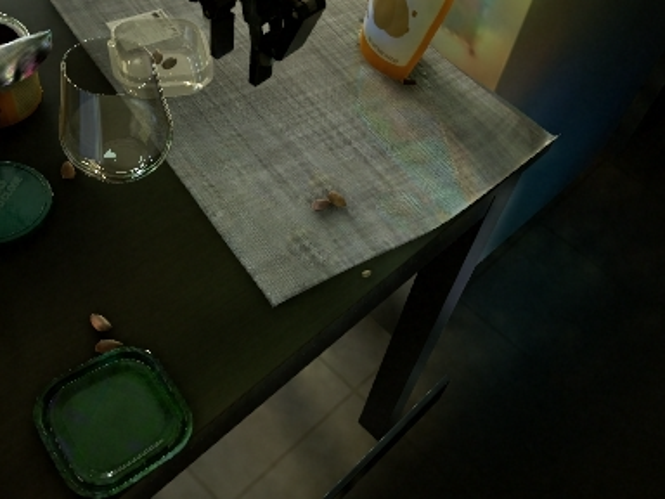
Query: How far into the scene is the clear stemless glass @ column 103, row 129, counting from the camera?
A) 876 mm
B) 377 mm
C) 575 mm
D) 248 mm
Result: C
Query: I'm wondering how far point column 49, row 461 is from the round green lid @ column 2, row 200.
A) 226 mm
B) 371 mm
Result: A
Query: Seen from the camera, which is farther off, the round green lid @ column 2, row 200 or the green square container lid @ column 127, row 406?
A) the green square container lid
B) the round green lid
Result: B
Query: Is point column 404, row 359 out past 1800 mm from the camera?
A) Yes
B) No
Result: B
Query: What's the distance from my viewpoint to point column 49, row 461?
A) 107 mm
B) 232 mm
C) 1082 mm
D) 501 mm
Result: D
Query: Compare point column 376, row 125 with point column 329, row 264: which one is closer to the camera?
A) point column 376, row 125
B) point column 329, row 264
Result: B
